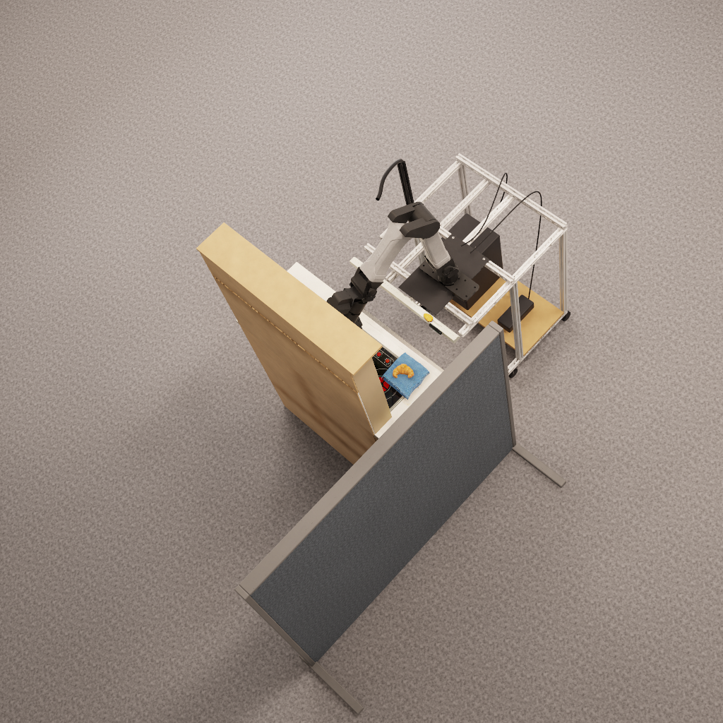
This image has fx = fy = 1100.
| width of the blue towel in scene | 0.11 m |
